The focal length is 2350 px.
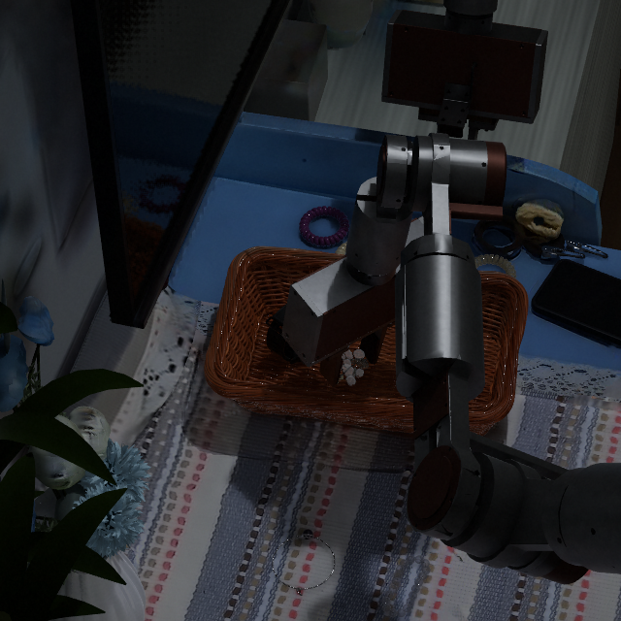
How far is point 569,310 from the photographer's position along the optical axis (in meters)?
2.354

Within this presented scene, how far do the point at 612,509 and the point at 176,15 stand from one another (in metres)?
0.669

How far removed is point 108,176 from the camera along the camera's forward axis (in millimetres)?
2007

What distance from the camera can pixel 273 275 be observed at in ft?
7.710

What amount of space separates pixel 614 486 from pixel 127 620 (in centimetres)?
54.3

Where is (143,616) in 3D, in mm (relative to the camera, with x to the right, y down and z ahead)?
(-148, 270, 2068)

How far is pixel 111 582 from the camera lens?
201.5 cm

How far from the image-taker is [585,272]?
2.388m

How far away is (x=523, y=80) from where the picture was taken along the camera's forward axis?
89.33 inches

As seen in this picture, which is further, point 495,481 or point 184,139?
point 184,139

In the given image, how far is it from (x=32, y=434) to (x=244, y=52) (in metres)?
0.794

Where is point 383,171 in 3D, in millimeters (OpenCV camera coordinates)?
(63, -119, 2005)

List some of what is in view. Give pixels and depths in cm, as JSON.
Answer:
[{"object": "purple coil ring", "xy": [302, 228], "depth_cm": 243.9}, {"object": "black phone", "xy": [585, 294], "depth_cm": 236.7}, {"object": "flower-shaped brooch", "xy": [350, 371], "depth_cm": 226.8}, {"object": "cream hair tie", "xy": [540, 210], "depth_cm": 241.9}, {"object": "beige coil ring", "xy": [507, 266], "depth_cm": 239.6}]

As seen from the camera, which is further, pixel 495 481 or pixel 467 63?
pixel 467 63

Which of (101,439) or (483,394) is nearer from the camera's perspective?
(101,439)

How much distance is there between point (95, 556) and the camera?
67.57 inches

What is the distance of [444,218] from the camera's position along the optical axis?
1.974 m

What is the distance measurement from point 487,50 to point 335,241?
0.944ft
